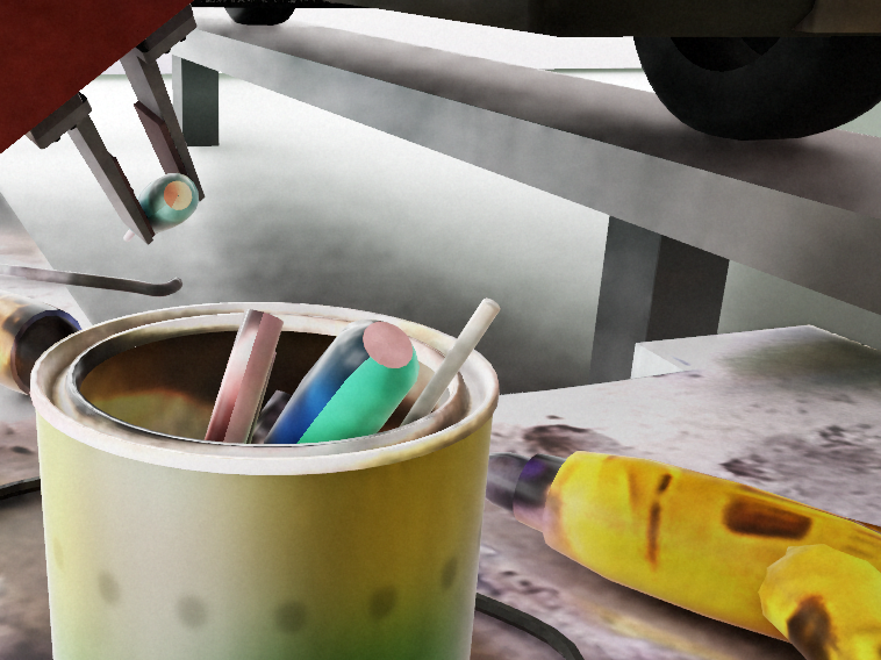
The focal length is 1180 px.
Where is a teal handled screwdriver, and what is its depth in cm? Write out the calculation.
Location: (181, 194)
Edge pixels: (158, 177), (181, 223)
Apparent size = √((181 - 158)² + (223 - 177)²) = 51 px
True size ≈ 2.2 cm
Distance = focal length · true size / apparent size = 1180 · 2.2 / 51 = 50.9 cm
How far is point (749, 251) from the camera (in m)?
1.622
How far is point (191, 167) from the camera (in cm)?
52.6
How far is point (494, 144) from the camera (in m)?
2.226
